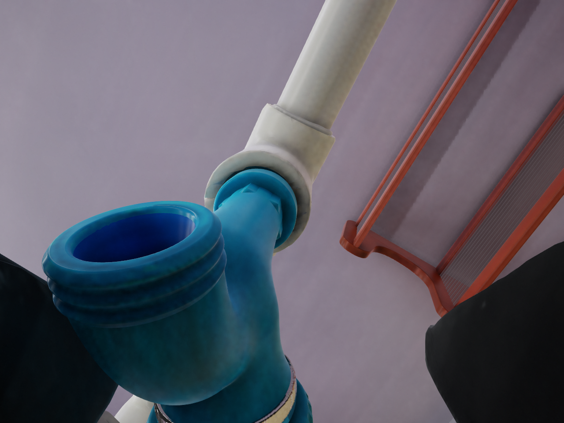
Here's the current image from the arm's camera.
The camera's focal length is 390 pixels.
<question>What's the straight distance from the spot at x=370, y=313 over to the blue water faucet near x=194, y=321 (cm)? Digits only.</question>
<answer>64.2</answer>
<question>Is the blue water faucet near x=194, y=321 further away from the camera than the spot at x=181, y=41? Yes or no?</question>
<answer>no</answer>
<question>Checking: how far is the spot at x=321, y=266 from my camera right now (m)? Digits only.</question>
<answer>0.643</answer>
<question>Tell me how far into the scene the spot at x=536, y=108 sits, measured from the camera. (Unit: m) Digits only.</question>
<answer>0.515</answer>
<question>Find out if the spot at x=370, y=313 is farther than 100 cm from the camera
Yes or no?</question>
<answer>no</answer>
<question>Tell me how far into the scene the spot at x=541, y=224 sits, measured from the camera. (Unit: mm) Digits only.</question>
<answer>552</answer>
